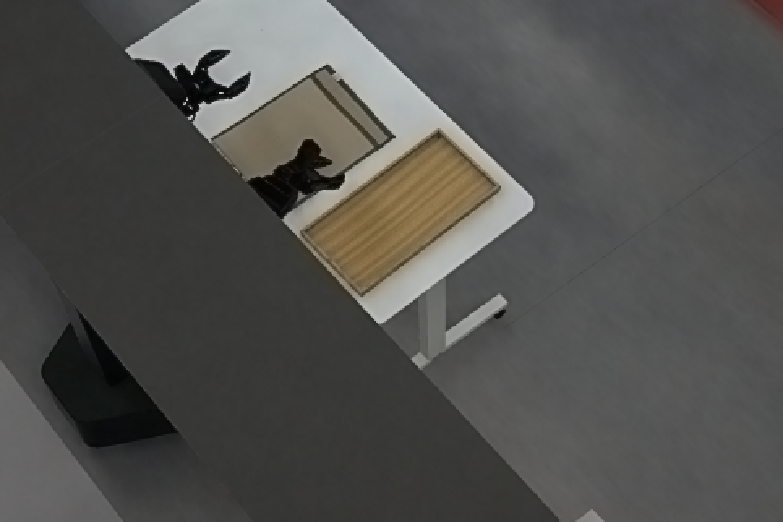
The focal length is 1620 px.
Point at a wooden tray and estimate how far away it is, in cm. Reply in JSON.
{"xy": [359, 235], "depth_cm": 445.4}
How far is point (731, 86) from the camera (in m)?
5.65
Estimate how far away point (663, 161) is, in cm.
550.3
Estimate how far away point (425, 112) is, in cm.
465.7
